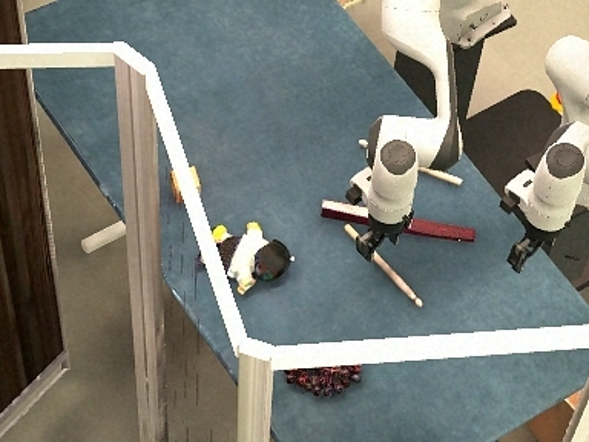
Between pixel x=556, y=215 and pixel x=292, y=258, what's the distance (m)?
0.61 metres.
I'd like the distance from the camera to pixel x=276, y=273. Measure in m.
3.39 metres.
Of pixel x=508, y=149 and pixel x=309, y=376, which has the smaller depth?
Pixel x=309, y=376.
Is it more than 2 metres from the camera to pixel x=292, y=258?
Yes.
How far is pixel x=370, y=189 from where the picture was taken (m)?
3.23 metres.
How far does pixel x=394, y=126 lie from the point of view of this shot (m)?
3.20 metres.
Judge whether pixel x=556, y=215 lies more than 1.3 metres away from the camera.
Yes.
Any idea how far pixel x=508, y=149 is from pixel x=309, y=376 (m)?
1.26 metres.
